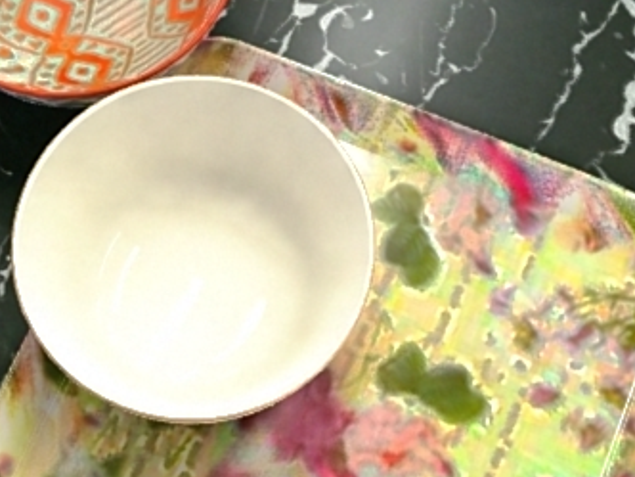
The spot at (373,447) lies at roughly 55.8 centimetres from the camera.
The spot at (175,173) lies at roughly 56.8 centimetres from the camera.
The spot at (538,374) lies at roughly 57.0 centimetres from the camera.
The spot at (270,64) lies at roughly 59.2 centimetres from the camera.
